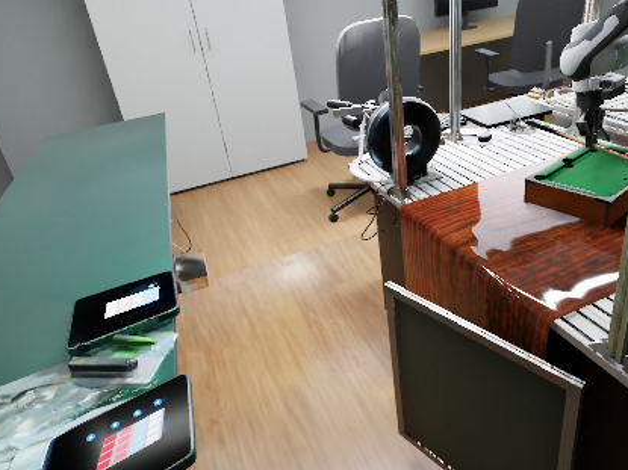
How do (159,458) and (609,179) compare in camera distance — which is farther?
(609,179)

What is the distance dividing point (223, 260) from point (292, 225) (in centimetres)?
48.2

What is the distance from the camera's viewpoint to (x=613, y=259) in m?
1.09

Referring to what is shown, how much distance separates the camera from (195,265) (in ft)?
8.74

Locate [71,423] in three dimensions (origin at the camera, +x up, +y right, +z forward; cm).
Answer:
(-32.5, -41.5, 90.6)

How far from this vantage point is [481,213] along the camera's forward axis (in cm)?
135.6

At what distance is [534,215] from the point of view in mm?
1307

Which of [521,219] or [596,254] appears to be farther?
[521,219]

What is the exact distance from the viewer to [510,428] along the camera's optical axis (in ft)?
3.72

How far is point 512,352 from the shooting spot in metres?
1.02

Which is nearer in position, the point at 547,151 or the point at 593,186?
the point at 593,186

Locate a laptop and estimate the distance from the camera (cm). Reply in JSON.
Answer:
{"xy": [480, 114], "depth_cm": 203.9}

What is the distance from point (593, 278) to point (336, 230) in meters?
1.92

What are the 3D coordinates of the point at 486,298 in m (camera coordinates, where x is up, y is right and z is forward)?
(-0.146, 0.403, 1.148)

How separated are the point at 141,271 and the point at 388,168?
0.78 metres

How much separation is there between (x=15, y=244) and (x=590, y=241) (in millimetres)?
1636

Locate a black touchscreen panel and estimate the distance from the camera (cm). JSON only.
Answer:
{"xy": [123, 463], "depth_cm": 80.2}

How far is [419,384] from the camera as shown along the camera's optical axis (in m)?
1.36

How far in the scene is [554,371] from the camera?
0.96 metres
